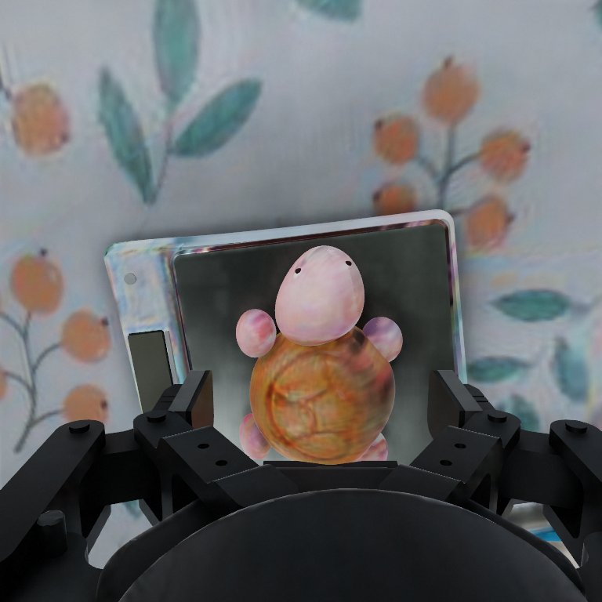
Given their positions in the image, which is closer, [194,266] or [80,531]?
[80,531]

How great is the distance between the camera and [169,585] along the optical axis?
0.216 ft

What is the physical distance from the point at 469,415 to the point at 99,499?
0.100 metres

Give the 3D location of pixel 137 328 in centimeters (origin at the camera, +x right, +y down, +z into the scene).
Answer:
(-6.1, 1.0, 21.7)

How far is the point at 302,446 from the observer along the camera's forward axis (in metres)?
0.193

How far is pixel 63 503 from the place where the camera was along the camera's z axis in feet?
0.402

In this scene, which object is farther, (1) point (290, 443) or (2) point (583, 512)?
(1) point (290, 443)

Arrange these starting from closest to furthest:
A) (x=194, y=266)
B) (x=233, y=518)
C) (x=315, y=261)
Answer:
(x=233, y=518), (x=315, y=261), (x=194, y=266)

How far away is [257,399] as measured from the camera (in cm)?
19.8

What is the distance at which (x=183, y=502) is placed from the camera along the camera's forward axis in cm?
13.4

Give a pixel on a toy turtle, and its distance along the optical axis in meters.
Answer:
[320,376], 0.185 meters

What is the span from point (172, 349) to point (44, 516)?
4.35 inches

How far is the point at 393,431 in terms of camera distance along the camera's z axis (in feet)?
0.716

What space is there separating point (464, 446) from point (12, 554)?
3.58 inches

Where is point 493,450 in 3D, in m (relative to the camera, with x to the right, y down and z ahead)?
(0.042, 0.033, 0.129)

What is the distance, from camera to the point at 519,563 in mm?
66

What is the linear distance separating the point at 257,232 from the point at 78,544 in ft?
0.410

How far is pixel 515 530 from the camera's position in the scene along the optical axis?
4.27 inches
